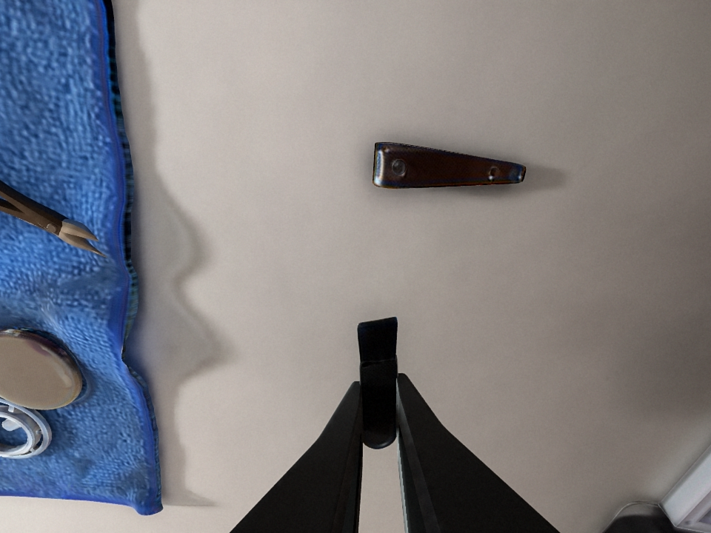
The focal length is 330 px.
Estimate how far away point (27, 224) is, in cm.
11.6
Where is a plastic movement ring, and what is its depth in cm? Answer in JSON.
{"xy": [24, 417], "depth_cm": 14.8}
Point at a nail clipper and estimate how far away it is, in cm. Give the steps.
Location: (476, 171)
Opposite edges: (373, 165), (523, 165)
Size in the image = 523 - 373 = 150 px
Actual size ~ 5.0 cm
Distance = focal length * actual size / size in the image = 330 * 5.0 / 150 = 11.0 cm
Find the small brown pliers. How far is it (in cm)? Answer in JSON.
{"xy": [32, 208], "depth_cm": 10.8}
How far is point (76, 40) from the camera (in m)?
0.095
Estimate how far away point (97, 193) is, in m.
0.110
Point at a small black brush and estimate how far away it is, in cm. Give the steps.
Location: (370, 333)
Opposite edges: (360, 383), (396, 382)
Size in the image = sqrt((396 - 360)**2 + (383 - 382)**2) = 36 px
Actual size ~ 1.1 cm
Distance = focal length * actual size / size in the image = 330 * 1.1 / 36 = 10.1 cm
